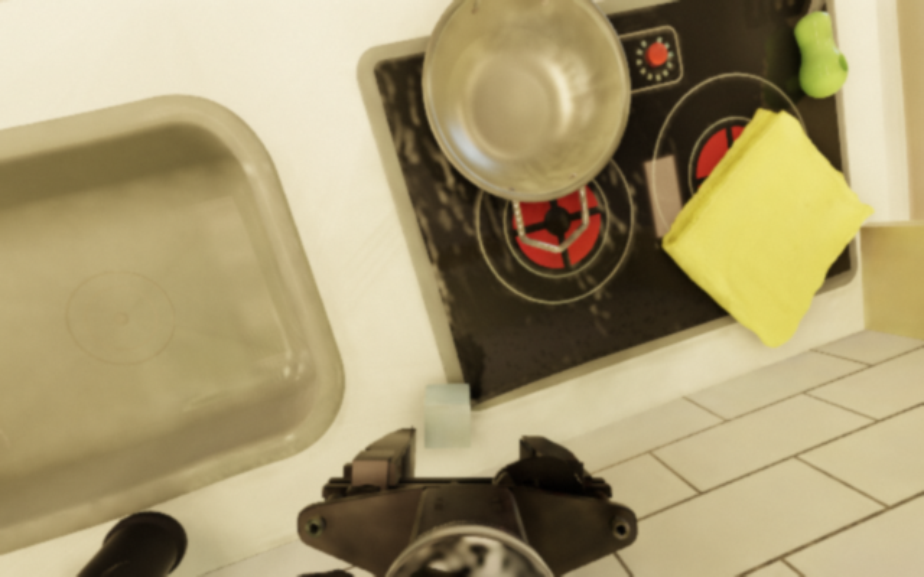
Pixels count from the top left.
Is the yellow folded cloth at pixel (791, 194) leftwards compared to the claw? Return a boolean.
false
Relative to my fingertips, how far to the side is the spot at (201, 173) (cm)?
left: 15.5 centimeters
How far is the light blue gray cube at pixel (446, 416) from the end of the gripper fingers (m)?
0.022 meters
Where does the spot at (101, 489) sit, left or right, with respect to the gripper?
left
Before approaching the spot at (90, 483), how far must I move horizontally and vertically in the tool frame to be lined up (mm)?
left: 194 millimeters; down: 22 millimeters
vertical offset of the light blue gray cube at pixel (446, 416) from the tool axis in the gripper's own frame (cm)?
up: 1.5 centimeters
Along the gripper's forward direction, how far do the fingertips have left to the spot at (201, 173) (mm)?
39 millimeters
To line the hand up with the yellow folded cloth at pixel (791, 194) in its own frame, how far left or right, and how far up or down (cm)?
right: 19.3 centimeters; up: 13.7 centimeters
